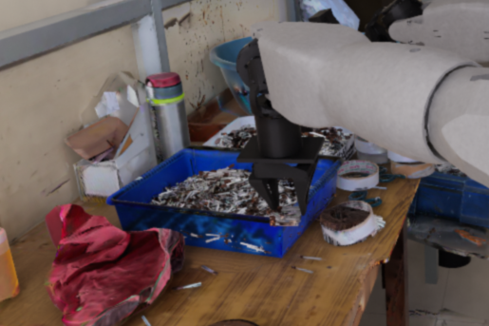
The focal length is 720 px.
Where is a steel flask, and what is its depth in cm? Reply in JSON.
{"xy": [175, 126], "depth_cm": 132.2}
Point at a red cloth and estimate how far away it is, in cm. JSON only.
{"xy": [112, 291], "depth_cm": 93.3}
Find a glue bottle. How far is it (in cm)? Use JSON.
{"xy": [3, 275], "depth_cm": 98.2}
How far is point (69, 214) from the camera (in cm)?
100.0
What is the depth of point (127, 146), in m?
1.30
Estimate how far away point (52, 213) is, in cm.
103.4
